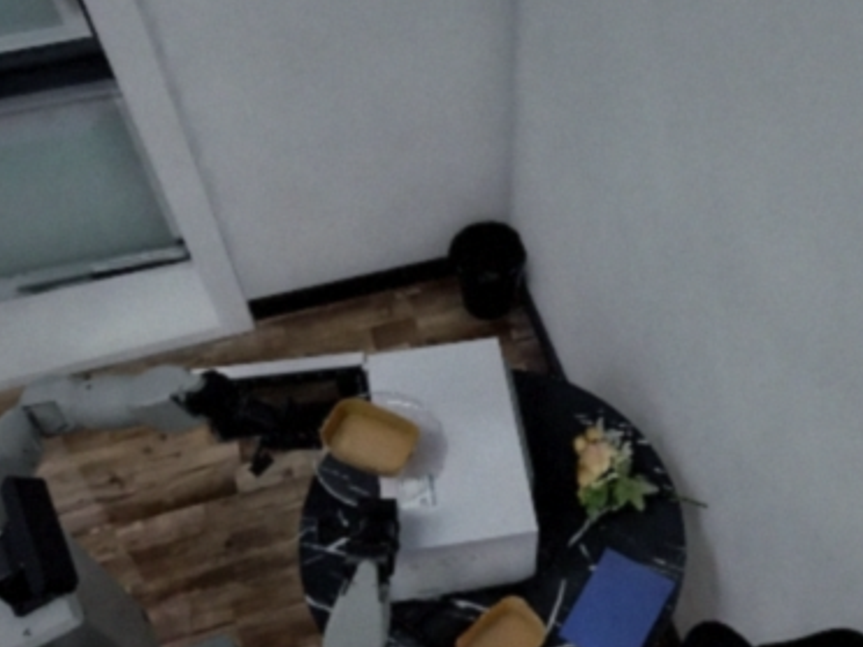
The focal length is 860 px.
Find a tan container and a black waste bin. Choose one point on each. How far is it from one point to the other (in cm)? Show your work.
Tan container: pixel (363, 425), depth ≈ 159.2 cm
Black waste bin: pixel (495, 272), depth ≈ 305.2 cm
Offset in the image plane ≈ 53.0 cm
Depth offset = 305.2 - 159.2 = 146.0 cm
Straight-line distance = sqrt(offset in the image plane^2 + depth offset^2) = sqrt(53.0^2 + 146.0^2) = 155.3 cm
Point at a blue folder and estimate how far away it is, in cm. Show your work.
Location: (599, 611)
Edges: (582, 590), (649, 628)
Size in pixels = sqrt((649 - 582)^2 + (628 - 590)^2) = 77 px
Physical size ≈ 14.6 cm
Depth = focal length * physical size / size in pixels = 860 * 14.6 / 77 = 163.1 cm
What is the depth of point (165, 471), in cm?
267.2
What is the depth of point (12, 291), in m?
2.955
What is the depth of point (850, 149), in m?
1.098
